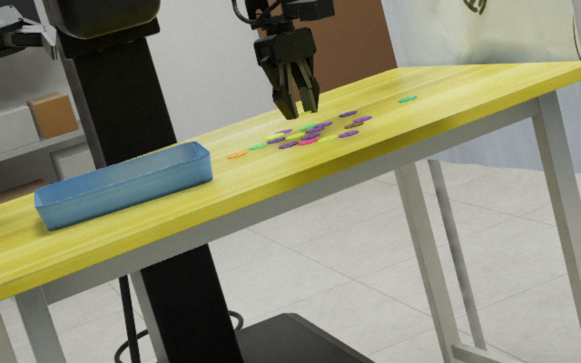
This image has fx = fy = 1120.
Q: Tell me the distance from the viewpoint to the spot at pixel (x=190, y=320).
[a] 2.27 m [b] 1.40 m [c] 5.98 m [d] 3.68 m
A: a
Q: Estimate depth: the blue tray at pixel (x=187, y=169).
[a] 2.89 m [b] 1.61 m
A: b
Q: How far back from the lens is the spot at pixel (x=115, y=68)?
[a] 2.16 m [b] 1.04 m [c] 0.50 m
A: a
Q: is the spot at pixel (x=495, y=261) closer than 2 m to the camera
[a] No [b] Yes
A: a
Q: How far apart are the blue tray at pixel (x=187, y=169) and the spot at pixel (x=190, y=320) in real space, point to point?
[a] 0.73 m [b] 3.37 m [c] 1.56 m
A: a
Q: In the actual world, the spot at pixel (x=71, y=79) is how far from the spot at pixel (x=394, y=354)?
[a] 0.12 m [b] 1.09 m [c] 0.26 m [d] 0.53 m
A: b
